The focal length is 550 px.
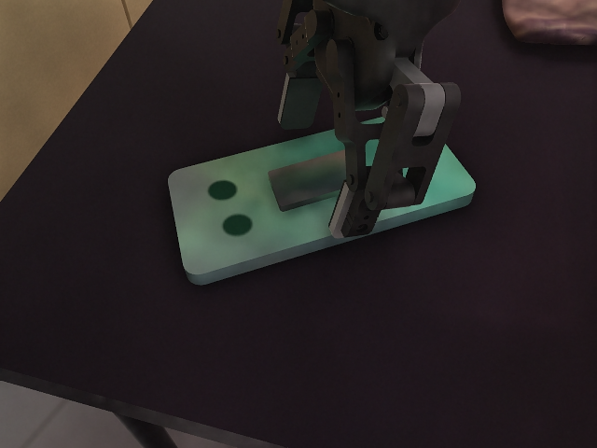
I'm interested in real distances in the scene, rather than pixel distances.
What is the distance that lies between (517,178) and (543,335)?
0.356ft

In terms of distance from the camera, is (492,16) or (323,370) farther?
(492,16)

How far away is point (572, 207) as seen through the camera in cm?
32.7

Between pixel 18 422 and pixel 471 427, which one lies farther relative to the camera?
pixel 18 422

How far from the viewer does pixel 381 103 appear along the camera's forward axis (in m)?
0.255

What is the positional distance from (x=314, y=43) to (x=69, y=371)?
205mm

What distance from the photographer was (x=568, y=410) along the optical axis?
0.253 metres

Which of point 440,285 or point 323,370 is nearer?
point 323,370

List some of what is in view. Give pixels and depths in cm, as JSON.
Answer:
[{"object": "small rectangular block", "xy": [287, 185], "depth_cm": 32.3}]

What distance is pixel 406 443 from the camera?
9.70 inches

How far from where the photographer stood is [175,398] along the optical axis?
26.3 cm

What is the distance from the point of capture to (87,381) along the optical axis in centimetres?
27.0

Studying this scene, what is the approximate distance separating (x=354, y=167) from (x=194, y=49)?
0.810ft

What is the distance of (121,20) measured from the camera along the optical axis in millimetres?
764

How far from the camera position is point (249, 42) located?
0.445 m

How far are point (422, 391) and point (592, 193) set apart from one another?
0.171 metres

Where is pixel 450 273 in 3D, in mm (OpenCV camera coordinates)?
(84, 28, 301)

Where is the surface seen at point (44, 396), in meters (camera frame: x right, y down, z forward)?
(-0.346, 0.234, 0.743)
